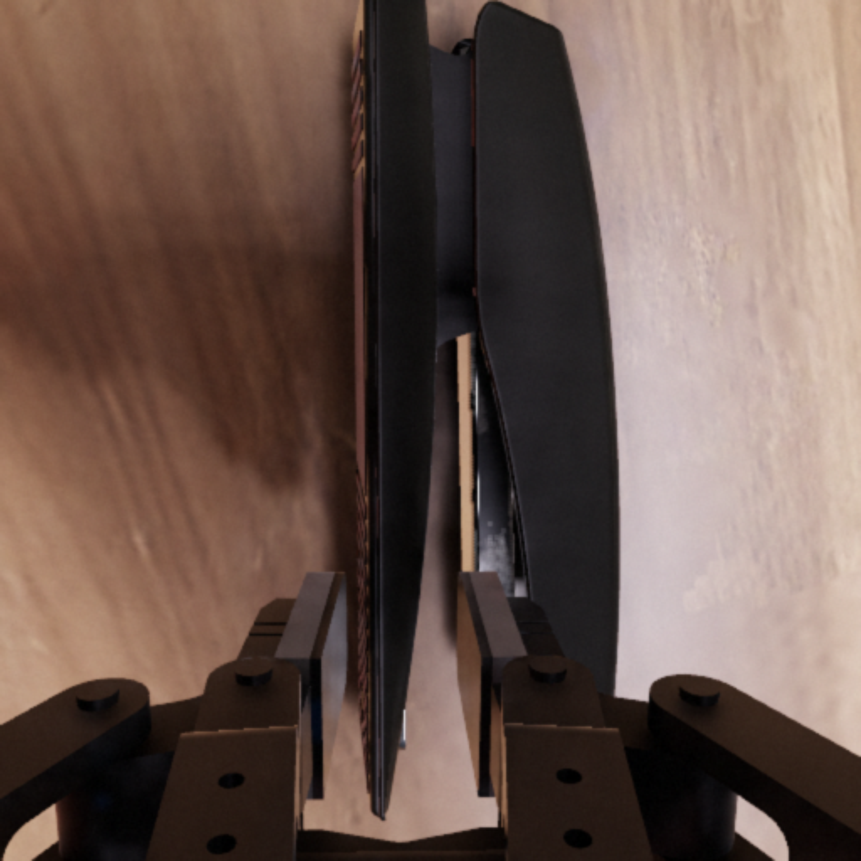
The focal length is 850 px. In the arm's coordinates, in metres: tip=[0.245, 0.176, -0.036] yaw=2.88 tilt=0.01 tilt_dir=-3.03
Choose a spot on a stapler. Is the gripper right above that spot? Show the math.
Stapler: pixel (433, 148)
Going straight down, the gripper lands at: (401, 614)
Error right in the picture ~ 0.004 m
Error up in the picture ~ 0.085 m
Picture right, in the arm's axes = (cos(yaw), sin(yaw)) = (cos(2.88), sin(2.88)) = (-0.966, 0.259)
Picture up, in the arm's axes = (-sin(yaw), cos(yaw)) = (-0.259, -0.966)
Move = error right * picture right + error up * picture up = 0.004 * (-0.966, 0.259) + 0.085 * (-0.259, -0.966) = (-0.026, -0.081) m
New position = tip + move = (0.245, 0.176) + (-0.026, -0.081) = (0.219, 0.095) m
Length of the move = sqrt((-0.026)**2 + (-0.081)**2) = 0.085 m
Lined up (within 0.02 m)? 0.085 >= 0.02, so no
